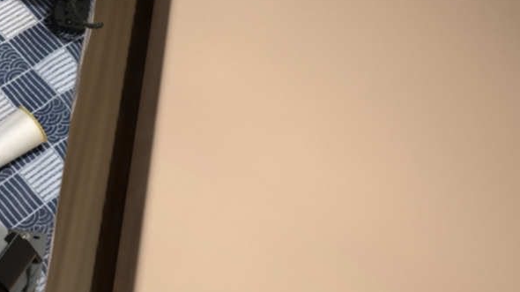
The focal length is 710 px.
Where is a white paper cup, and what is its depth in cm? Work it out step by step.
Location: (10, 146)
Edge pixels: (0, 124), (24, 152)
Span in pixels = sqrt((24 - 0)^2 + (152 - 124)^2) = 37 px
Physical span ≈ 6.3 cm
Distance from the camera = focal length * physical span / span in pixels = 710 * 6.3 / 37 = 120.9 cm
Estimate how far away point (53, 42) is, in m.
1.37
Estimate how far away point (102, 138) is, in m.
2.15
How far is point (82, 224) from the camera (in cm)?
200.6
